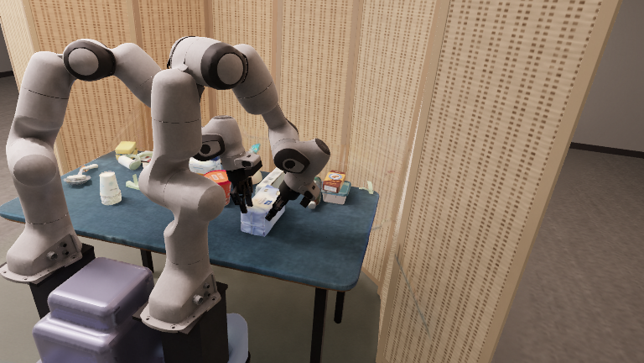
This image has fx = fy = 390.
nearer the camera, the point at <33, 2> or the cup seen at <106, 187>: the cup seen at <106, 187>
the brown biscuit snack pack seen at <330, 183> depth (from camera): 1.7 m
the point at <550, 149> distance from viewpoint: 1.0 m
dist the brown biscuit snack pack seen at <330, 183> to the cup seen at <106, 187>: 0.9 m
